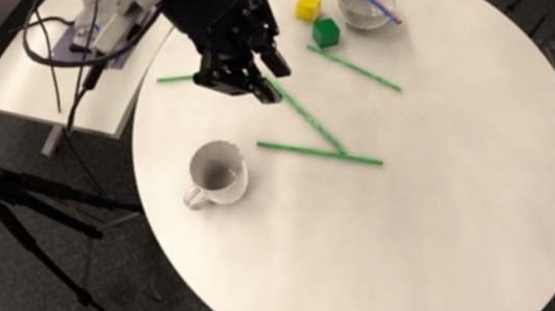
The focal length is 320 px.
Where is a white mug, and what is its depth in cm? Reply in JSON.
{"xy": [225, 164], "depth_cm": 58.2}
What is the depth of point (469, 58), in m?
0.780
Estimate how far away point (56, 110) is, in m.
0.632
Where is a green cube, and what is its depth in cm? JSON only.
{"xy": [327, 29], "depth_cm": 71.0}
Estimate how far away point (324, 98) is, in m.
0.683
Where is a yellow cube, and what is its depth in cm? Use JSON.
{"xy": [308, 10], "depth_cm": 75.2}
